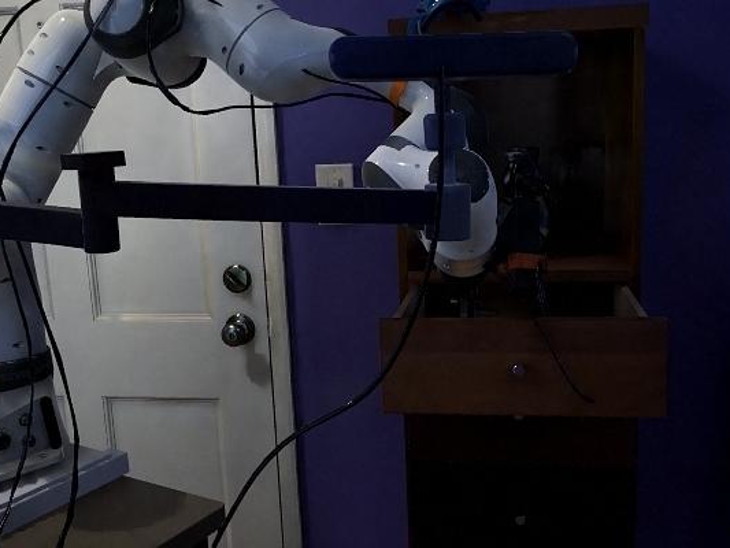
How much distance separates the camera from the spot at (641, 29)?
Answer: Depth: 1.17m.
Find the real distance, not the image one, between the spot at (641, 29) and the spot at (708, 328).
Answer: They're about 0.71m apart.
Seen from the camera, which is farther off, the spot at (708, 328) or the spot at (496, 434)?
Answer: The spot at (708, 328) is more distant.
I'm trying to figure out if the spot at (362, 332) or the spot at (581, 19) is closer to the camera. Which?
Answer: The spot at (581, 19) is the nearer one.
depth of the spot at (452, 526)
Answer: 1.34m from the camera.
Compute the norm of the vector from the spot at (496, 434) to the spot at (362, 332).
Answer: They're about 0.52m apart.
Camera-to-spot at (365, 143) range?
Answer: 1.67m or so.
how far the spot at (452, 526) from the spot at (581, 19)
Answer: roughly 0.81m
